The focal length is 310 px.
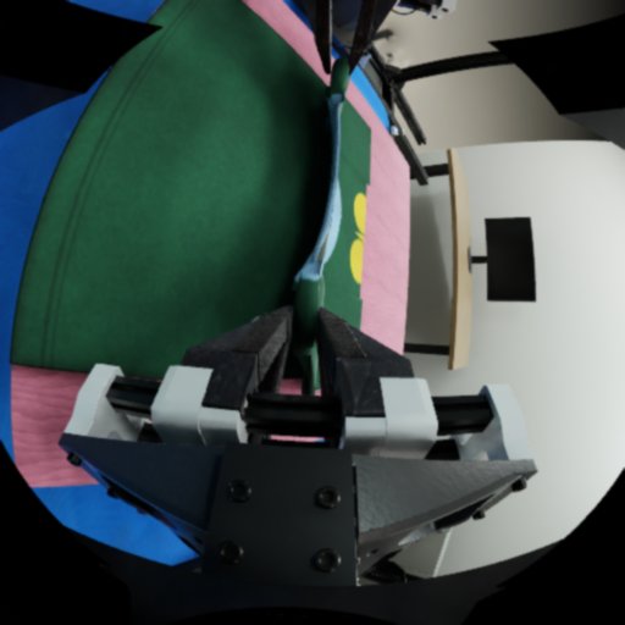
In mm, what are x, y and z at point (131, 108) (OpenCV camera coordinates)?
(-90, -102, 112)

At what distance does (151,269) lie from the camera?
0.134m

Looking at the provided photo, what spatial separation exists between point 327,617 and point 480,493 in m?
0.070

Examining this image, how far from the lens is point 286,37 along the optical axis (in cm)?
20.8

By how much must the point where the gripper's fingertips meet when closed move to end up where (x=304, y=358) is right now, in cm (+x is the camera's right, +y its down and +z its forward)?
(-0.1, 2.9, 0.9)

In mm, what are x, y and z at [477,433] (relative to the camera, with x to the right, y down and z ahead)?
(59, 44, 94)

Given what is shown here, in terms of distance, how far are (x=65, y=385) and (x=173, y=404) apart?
2.87 inches

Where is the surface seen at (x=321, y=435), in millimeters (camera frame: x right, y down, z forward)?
(3, 38, 91)

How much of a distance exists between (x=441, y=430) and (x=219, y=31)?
0.263 m

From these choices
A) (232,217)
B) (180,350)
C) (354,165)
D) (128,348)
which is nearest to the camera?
(128,348)

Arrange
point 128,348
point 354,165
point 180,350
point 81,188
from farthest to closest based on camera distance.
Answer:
point 354,165 → point 180,350 → point 128,348 → point 81,188

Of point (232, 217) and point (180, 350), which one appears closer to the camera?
point (180, 350)

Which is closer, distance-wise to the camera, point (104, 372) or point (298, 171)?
point (104, 372)

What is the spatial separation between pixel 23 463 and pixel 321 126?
319mm

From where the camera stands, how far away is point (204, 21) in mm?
134

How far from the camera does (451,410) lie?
3.63 inches

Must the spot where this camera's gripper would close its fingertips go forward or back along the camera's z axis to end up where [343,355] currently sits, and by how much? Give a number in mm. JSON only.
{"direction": "back", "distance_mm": 73}

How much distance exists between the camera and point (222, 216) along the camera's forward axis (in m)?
0.168

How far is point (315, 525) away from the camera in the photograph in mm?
45

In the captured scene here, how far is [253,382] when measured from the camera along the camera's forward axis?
0.297 feet

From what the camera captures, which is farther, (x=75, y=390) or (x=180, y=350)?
(x=180, y=350)

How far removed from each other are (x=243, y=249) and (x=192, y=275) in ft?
0.133

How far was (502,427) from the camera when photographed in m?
0.080

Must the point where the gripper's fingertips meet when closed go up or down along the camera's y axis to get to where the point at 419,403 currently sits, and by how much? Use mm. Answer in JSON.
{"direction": "down", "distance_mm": 29}

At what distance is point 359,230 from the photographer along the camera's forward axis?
299mm

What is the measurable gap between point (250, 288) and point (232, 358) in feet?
0.334

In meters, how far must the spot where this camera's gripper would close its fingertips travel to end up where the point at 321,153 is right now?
0.161
